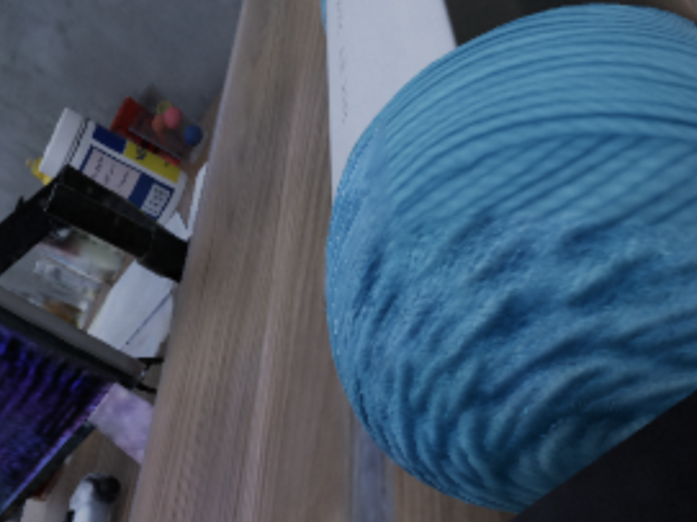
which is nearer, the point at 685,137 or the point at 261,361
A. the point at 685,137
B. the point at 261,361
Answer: A. the point at 685,137
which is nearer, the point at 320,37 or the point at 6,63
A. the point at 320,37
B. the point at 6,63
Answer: A. the point at 320,37
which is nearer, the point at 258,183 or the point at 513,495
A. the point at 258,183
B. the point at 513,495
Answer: B. the point at 513,495
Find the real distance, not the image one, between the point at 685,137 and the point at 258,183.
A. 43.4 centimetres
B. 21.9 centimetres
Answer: A. 43.4 centimetres
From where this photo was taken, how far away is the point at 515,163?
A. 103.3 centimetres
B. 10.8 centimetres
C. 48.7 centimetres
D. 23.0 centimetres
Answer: B. 10.8 centimetres
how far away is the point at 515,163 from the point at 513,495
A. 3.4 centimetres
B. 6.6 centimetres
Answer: B. 6.6 centimetres
